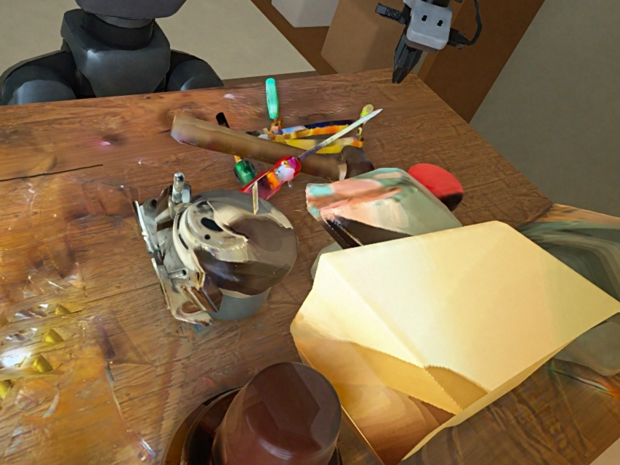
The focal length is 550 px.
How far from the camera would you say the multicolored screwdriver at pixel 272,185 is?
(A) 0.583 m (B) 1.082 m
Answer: (A) 0.583 m
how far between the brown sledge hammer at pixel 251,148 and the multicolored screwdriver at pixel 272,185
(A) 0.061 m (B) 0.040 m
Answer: (A) 0.061 m
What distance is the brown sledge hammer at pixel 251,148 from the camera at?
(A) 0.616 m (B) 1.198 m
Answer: (A) 0.616 m
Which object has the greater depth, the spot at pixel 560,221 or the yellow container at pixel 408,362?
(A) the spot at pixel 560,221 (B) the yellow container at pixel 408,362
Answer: (A) the spot at pixel 560,221
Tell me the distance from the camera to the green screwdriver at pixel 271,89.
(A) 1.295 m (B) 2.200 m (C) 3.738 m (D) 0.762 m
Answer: (D) 0.762 m
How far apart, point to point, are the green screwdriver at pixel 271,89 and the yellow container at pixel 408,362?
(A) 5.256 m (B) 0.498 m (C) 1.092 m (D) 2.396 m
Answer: (B) 0.498 m
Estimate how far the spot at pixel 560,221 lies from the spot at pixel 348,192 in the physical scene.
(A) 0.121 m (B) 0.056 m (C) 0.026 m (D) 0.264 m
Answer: (D) 0.264 m
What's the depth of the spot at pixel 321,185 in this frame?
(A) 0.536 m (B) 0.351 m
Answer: (A) 0.536 m
